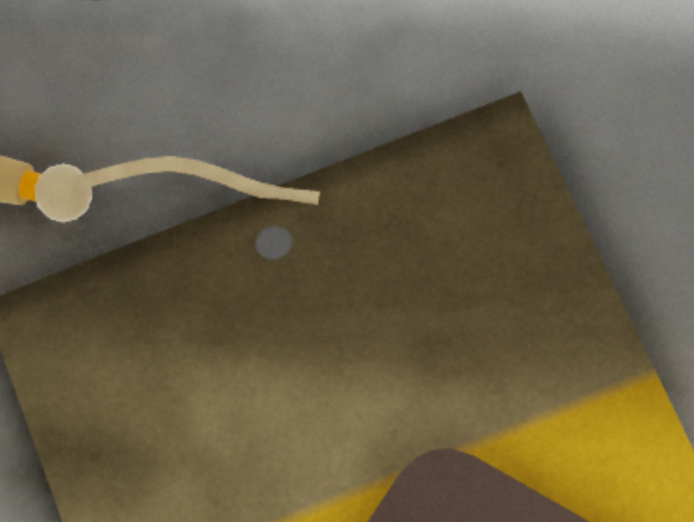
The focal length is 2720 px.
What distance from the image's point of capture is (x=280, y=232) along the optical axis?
1.079ft

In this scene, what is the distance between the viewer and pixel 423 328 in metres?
0.322

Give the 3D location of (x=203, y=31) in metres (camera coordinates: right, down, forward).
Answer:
(-0.019, -0.030, 0.356)

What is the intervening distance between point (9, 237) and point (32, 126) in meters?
0.016

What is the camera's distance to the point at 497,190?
0.329 metres

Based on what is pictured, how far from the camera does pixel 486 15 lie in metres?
0.355

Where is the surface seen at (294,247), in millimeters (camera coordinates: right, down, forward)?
(-6, -2, 328)

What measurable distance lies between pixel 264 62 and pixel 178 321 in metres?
0.044

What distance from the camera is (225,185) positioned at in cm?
34.6

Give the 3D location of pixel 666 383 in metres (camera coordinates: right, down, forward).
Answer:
(0.039, 0.015, 0.331)

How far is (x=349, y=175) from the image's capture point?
0.331 m

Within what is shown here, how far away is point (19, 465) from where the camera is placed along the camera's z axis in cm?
33.0

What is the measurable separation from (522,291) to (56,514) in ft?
0.203

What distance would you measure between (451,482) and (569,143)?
60 millimetres

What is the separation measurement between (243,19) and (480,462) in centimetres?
8.0

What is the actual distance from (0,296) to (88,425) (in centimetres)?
2.0

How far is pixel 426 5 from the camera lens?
0.356 metres

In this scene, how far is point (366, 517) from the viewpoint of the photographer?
1.029 ft
